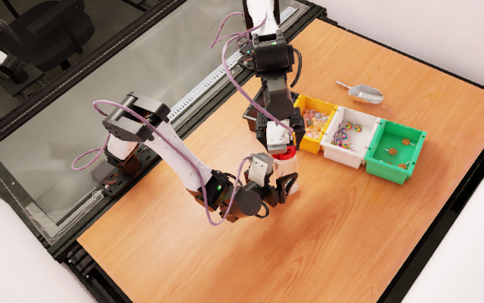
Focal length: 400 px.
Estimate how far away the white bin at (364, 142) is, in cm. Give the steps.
Physical size ≈ 12.0 cm
Edges: (327, 127), (369, 144)
Size in the image = √((369 − 327)² + (144 − 127)²) = 45 px
Depth = focal length × physical size / size in the image = 400 × 12.0 / 45 = 106.7 cm
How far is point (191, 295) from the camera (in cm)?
97.7
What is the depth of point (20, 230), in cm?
104.2
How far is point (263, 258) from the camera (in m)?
1.002
